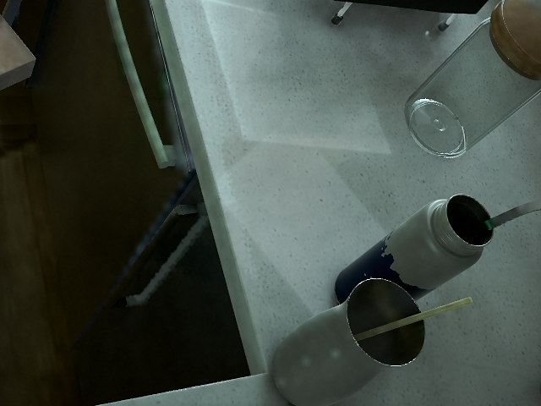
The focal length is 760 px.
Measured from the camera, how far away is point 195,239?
0.946 metres

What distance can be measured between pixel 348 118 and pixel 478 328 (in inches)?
12.18

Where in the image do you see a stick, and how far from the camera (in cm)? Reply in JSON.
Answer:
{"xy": [459, 303], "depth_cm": 66.0}

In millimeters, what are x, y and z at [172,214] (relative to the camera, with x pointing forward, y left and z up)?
(925, 119, -14)

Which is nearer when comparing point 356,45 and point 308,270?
point 308,270

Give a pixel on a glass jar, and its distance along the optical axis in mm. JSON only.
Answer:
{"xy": [495, 86], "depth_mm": 908}

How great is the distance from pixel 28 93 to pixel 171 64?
1.050m

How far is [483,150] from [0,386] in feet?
3.474

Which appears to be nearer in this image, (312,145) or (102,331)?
(312,145)

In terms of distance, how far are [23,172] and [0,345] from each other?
416mm

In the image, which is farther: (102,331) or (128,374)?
(102,331)

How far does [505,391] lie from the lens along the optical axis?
89.5 centimetres

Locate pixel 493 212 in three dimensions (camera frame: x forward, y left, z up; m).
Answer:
(1.028, -0.300, -0.013)

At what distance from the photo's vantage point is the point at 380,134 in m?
1.006

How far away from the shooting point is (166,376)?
3.484ft

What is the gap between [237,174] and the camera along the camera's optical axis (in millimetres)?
876

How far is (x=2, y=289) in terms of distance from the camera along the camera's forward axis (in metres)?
1.627

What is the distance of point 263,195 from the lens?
87.7 cm

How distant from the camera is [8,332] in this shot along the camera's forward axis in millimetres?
1592
